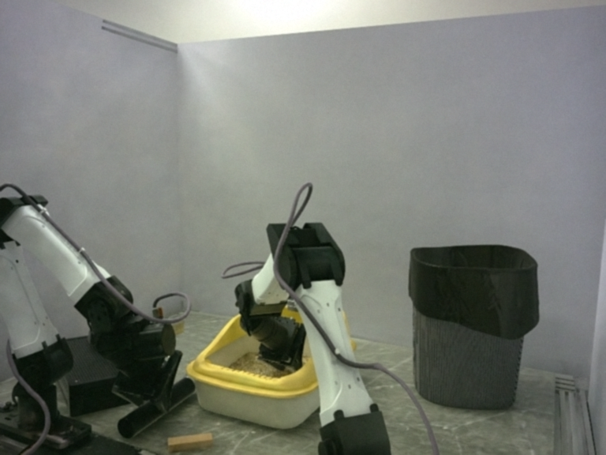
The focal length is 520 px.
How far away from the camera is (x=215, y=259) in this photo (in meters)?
1.685

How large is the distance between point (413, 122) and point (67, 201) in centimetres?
91.9

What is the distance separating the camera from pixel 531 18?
1.233m

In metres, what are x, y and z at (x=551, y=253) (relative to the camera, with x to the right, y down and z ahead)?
(0.611, 0.063, 1.271)

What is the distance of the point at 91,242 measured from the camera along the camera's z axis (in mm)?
1396

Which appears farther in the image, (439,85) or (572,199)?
(439,85)

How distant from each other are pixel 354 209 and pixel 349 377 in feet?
2.679

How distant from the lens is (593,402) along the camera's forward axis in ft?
3.773

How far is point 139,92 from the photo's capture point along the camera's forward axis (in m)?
1.515

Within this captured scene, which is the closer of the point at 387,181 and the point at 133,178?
the point at 387,181

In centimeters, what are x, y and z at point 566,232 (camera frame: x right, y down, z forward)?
(64.0, 1.2, 125.2)

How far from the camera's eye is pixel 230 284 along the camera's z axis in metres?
1.671

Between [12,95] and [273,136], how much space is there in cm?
68.6

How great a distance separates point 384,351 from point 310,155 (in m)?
0.589

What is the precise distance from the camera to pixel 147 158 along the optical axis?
1565mm

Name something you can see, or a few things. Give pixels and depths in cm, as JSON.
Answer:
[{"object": "small brown block", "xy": [200, 444], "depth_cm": 89.1}, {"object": "black microphone", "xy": [132, 424], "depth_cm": 91.5}, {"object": "trash bin", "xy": [478, 287], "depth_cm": 99.4}]

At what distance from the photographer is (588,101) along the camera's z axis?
1.204 m

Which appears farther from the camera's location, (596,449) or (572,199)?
(572,199)
